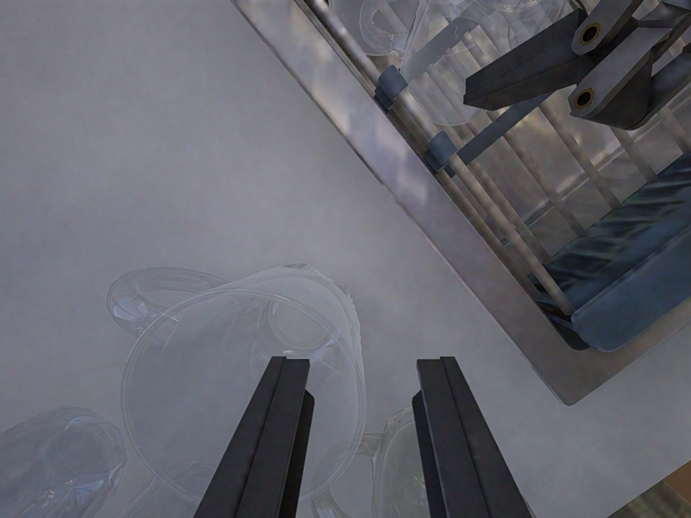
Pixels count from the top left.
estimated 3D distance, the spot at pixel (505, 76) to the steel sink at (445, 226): 75 mm
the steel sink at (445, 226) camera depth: 161 mm
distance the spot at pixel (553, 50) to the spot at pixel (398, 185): 84 mm
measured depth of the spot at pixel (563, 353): 165 mm
